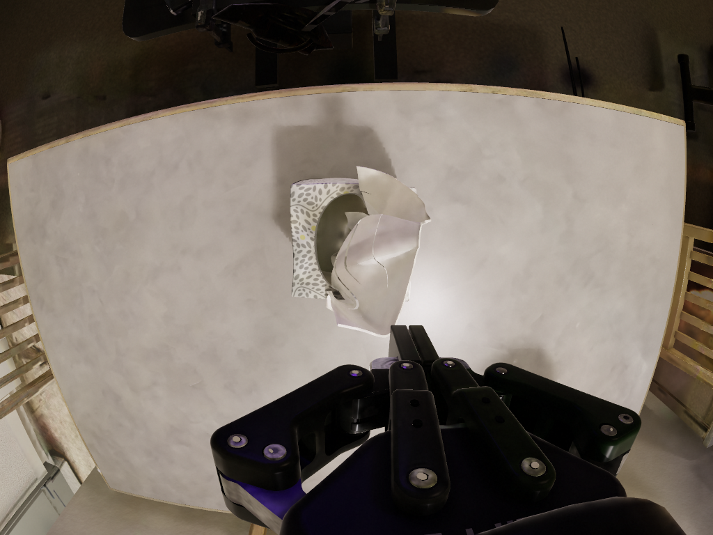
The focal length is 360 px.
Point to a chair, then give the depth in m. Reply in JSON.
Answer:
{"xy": [6, 407], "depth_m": 0.580}

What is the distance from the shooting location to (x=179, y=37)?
3.334ft

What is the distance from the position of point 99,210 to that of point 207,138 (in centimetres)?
20.8

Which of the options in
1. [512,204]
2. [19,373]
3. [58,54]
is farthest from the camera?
[58,54]

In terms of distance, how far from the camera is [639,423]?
0.077 metres

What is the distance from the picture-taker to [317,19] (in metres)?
0.390

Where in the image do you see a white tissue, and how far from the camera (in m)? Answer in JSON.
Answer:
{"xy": [395, 233], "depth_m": 0.236}

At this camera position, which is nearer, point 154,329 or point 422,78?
point 154,329

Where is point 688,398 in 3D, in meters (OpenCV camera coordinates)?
(1.201, 0.474, 0.839)

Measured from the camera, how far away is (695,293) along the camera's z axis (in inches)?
34.28

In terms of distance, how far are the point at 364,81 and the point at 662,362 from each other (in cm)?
153.6

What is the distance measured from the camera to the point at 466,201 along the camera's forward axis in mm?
443

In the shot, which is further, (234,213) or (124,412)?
(124,412)

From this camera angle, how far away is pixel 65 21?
0.946 meters

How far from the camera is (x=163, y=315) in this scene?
1.579ft

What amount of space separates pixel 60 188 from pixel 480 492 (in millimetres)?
641

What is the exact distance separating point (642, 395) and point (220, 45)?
993 millimetres

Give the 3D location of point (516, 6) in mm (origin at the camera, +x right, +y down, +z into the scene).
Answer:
(591, -965, 993)

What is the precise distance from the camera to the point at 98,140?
1.349 ft
